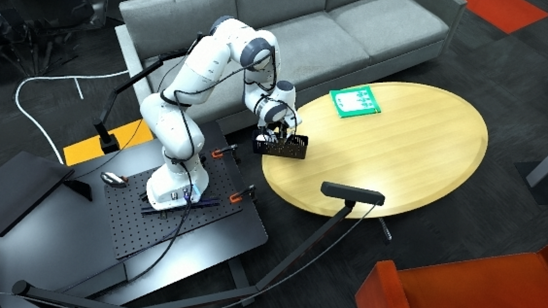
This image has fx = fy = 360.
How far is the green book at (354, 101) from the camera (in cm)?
202.0
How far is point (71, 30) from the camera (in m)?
2.555
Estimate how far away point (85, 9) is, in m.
2.417
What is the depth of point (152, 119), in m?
1.075
